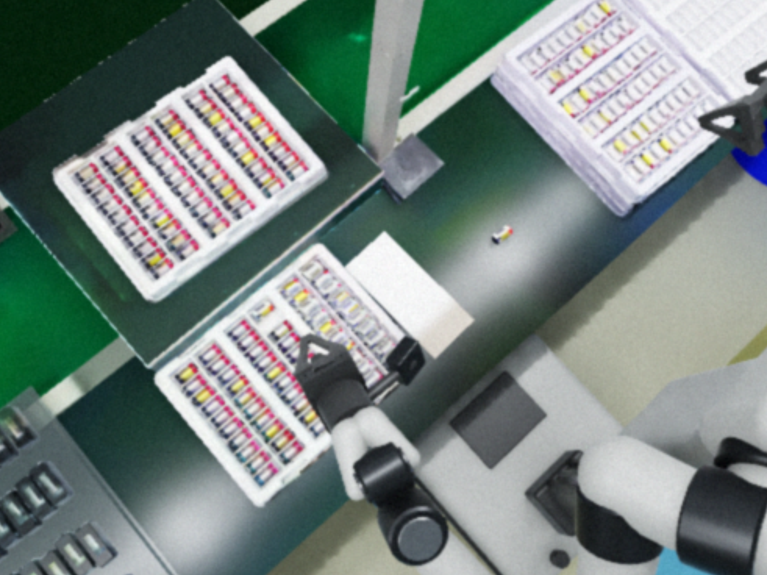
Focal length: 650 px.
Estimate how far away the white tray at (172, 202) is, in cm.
103.0
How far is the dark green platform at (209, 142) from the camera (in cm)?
105.8
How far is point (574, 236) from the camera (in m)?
1.150
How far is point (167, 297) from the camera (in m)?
1.005
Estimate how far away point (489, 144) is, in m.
1.185
